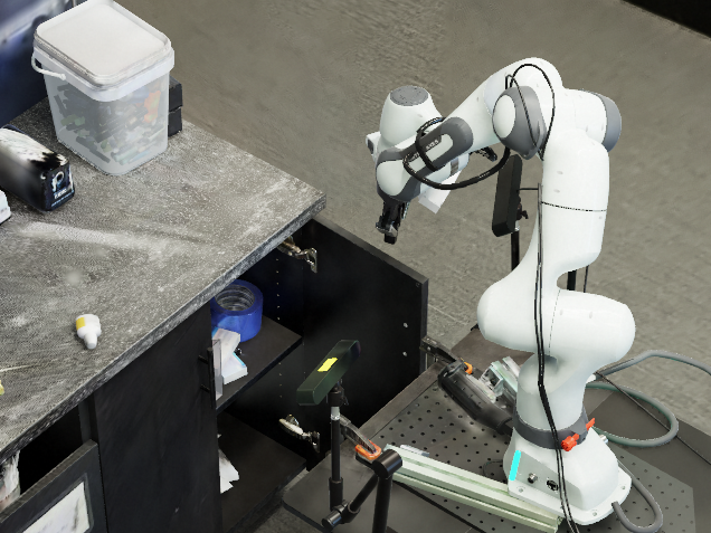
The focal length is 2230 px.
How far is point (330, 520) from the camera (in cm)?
371.3
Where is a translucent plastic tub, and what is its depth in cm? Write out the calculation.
Position in the image: (132, 123)
Edges: (50, 106), (167, 113)
Apparent size = √((167 − 50)² + (113 − 106)²) = 117 px
Actual size ≈ 22.9 cm
Distance from the camera = focal length × actual size ÷ apparent size = 2230 × 22.9 ÷ 117 = 436.5 cm
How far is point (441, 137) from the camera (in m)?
3.785
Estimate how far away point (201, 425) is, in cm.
429.8
